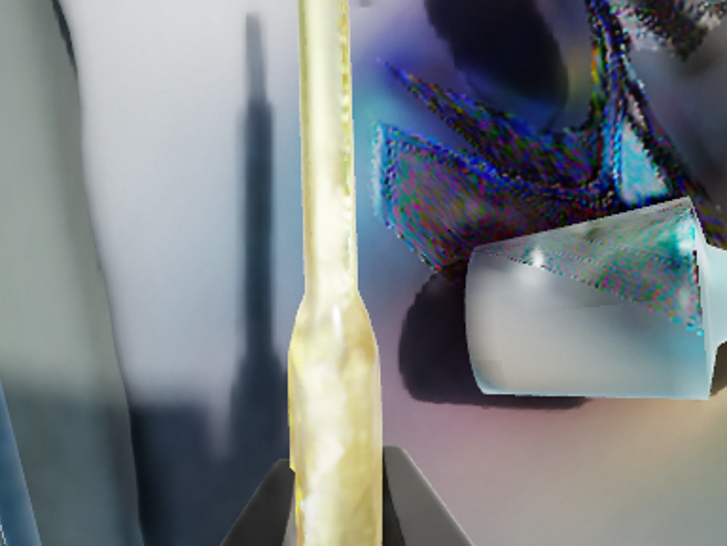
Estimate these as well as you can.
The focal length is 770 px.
Question: Which is nearest the camera out of the yellow screwdriver located at 330,459 and the spot at pixel 709,527?
Answer: The yellow screwdriver located at 330,459 is closer.

Question: Is the spot at pixel 621,76 more than 280 mm from where the picture was taken? True or false?
Answer: False.

Question: Find the distance between the spot at pixel 710,109 and the camera. Answer in mm.
Answer: Maybe 141 mm.

Question: Between the spot at pixel 722,213 and the spot at pixel 336,131, which is further from where the shot was taken?
Answer: Farther: the spot at pixel 722,213

